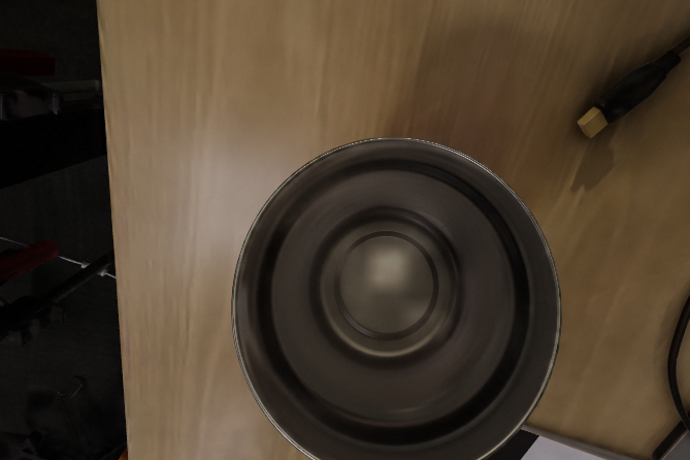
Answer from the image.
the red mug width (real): 8 centimeters
